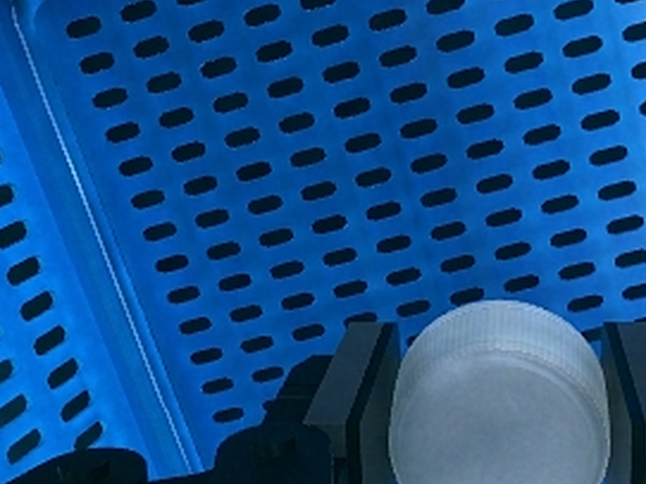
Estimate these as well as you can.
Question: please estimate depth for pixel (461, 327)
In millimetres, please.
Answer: about 140 mm

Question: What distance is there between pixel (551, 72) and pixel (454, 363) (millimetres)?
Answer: about 93 mm

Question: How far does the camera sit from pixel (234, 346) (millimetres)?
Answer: about 237 mm

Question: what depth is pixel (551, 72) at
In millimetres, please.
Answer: about 207 mm

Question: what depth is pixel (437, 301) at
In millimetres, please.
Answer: about 225 mm

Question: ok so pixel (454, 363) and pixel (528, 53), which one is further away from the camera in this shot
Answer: pixel (528, 53)

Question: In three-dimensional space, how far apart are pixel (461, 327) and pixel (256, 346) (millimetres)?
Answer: about 107 mm

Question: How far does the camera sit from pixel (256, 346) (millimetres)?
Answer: about 241 mm

